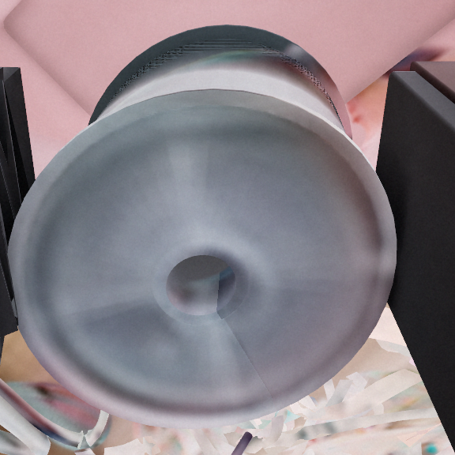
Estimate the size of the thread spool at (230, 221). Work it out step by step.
Actual size ≈ 6.1 cm
Opposite edges: (88, 404), (336, 86)
Size in pixels = √((336 − 88)² + (404 − 86)²) = 403 px
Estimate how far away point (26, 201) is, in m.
0.067
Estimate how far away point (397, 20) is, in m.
0.159
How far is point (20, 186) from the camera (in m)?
0.078
